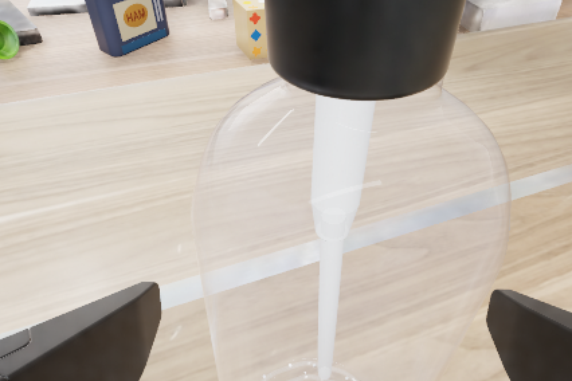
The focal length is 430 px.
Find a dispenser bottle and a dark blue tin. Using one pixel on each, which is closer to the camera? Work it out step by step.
Dispenser bottle: pixel (367, 297), depth: about 7.1 cm
Dark blue tin: pixel (134, 24), depth: about 54.1 cm
Compare the depths: 7.1 < 54.1
Closer to the camera: dispenser bottle
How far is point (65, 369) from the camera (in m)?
0.072
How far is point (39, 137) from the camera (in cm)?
33.9
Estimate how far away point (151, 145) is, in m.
0.334
